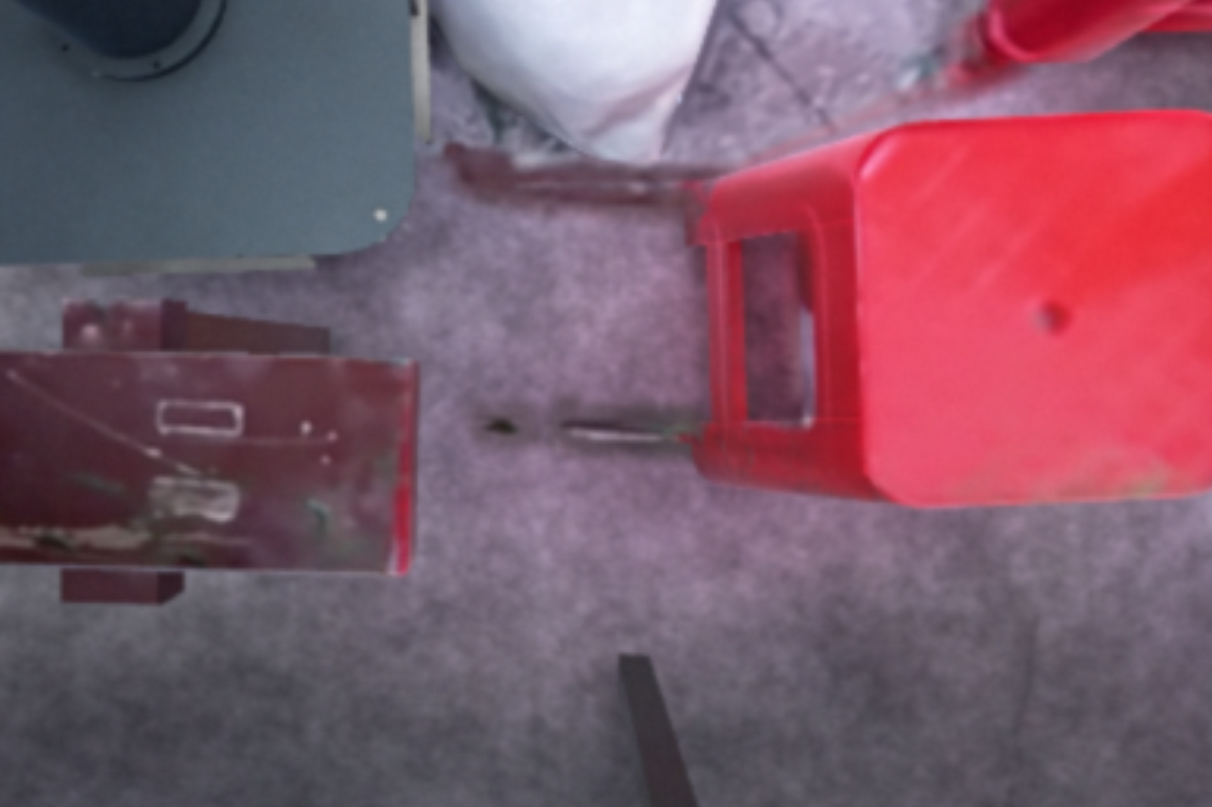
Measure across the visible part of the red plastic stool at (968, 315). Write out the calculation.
Actual size: about 28.1 cm
Endpoints: (963, 119), (974, 505)
Size in pixels = sqrt((974 - 963)^2 + (505 - 119)^2) = 386 px
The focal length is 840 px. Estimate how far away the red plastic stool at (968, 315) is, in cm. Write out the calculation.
Distance = focal length * actual size / size in pixels = 840 * 28.1 / 386 = 61.2 cm
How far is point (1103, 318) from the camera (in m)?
0.612
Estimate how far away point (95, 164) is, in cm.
80.5
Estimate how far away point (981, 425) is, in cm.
61.4
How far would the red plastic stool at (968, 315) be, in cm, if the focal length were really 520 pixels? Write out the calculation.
Distance = focal length * actual size / size in pixels = 520 * 28.1 / 386 = 37.9 cm
